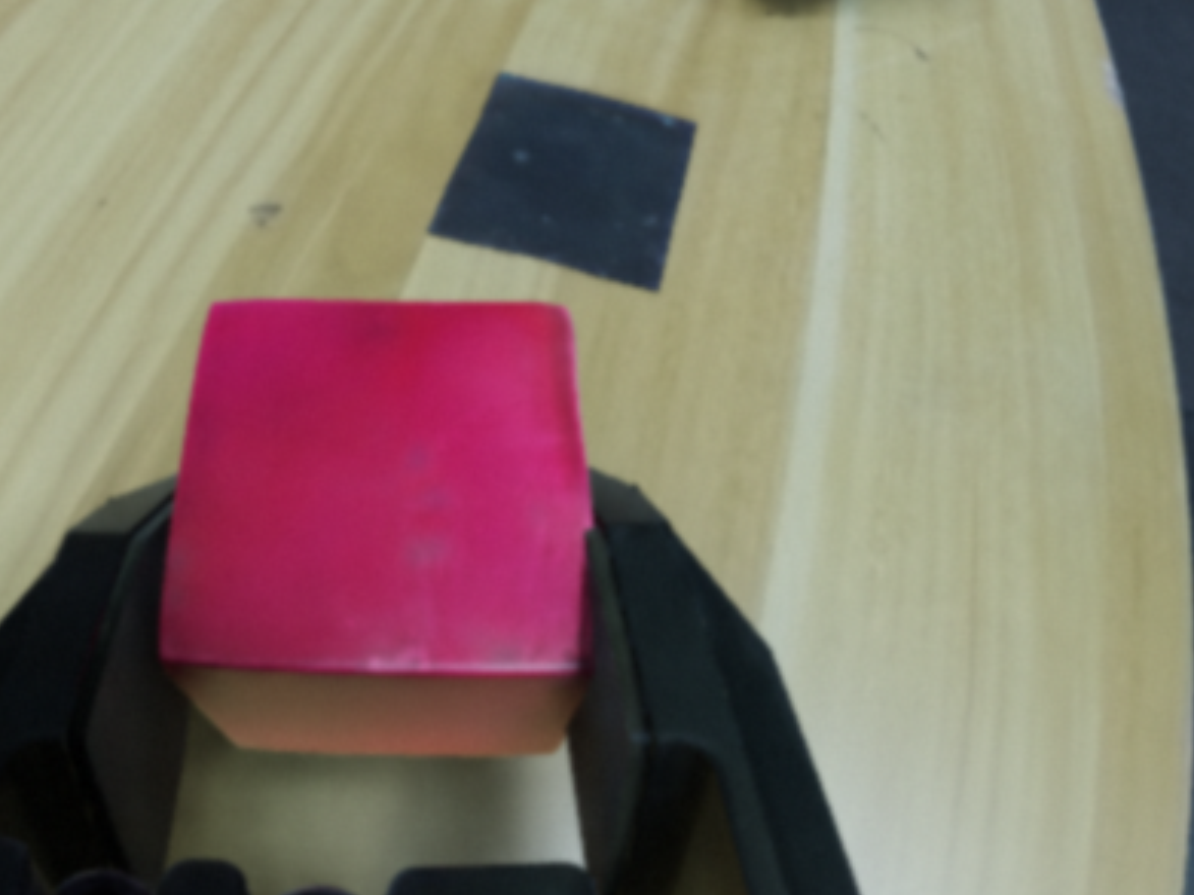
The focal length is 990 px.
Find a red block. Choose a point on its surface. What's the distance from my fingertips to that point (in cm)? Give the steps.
Where the fingertips would meet: pixel (397, 482), depth ≈ 11.6 cm
Red block: pixel (313, 563), depth ≈ 8.6 cm
Forward = object depth - fingertip depth = 8.6 - 11.6 = -3.0 cm
Right of the fingertips ≈ -0.6 cm
Down from the fingertips ≈ 0.3 cm
Distance = √(forward² + right² + down²) = √((-3.0)² + (-0.6)² + 0.3²) = 3.1 cm
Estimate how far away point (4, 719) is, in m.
0.064
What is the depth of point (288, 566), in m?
0.085
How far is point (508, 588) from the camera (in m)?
0.085
